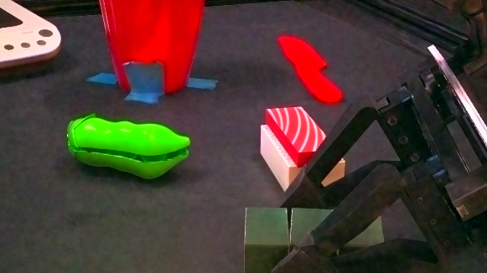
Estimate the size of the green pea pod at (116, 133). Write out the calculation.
Physical span ≈ 8.2 cm
Endpoints: (67, 128), (190, 143)
Span in pixels = √((190 − 67)² + (143 − 128)²) = 124 px
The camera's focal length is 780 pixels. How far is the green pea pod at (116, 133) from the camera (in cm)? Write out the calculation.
Distance from the camera = focal length × physical span / span in pixels = 780 × 8.2 / 124 = 51.6 cm
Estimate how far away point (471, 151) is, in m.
0.562
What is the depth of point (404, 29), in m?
0.868
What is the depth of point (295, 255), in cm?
35.2
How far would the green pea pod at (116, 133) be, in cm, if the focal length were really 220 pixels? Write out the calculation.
Distance from the camera = focal length × physical span / span in pixels = 220 × 8.2 / 124 = 14.5 cm
